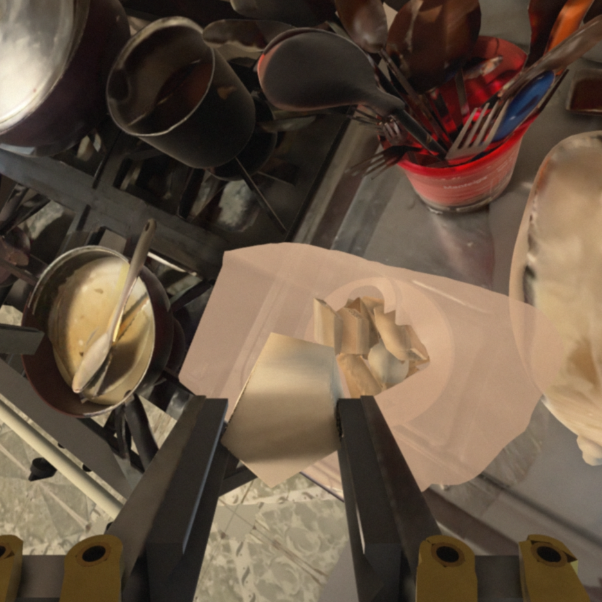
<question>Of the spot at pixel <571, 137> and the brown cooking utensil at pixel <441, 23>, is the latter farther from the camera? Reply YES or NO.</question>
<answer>NO</answer>
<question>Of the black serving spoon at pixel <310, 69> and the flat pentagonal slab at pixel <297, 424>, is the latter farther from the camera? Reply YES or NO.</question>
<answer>NO</answer>
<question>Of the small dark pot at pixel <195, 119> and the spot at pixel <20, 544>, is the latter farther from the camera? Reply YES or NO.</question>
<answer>NO</answer>
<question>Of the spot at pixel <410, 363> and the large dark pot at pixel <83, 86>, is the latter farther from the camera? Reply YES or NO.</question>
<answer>YES</answer>
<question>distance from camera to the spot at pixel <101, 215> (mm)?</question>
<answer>756 mm from the camera.</answer>
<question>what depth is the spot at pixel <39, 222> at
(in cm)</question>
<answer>95.6 cm.</answer>
